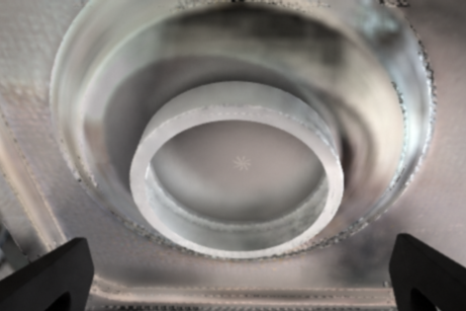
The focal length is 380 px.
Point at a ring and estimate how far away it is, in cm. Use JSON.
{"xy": [184, 114], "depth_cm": 10.9}
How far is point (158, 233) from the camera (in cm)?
17.0
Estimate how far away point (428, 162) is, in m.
0.151
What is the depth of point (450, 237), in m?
0.181
